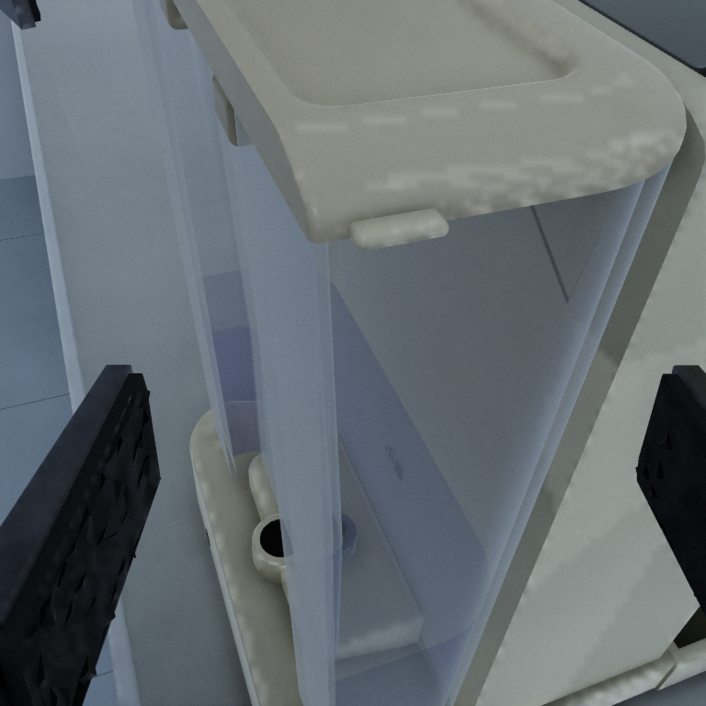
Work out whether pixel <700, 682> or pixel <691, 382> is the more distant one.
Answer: Pixel <700, 682>
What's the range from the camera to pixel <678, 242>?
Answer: Approx. 126 mm
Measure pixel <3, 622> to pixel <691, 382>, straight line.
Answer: Approx. 98 mm
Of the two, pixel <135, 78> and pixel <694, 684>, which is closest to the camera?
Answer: Pixel <694, 684>
